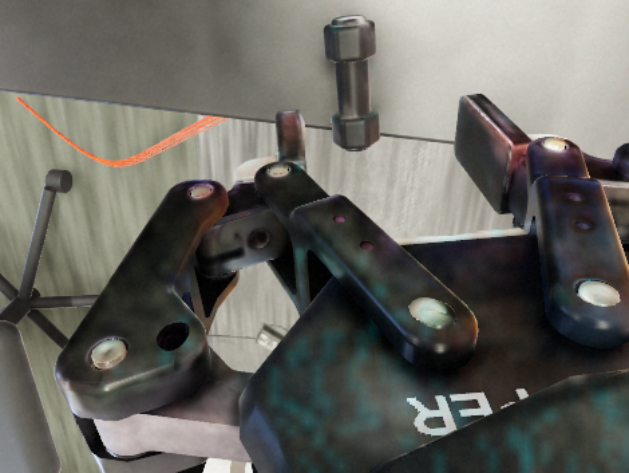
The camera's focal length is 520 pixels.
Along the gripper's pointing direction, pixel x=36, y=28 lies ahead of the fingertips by 9 centimetres.
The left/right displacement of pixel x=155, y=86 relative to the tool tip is 9 centimetres left.
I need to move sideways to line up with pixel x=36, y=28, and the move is 14 centimetres left.
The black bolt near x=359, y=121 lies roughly 5 centimetres from the fingertips.
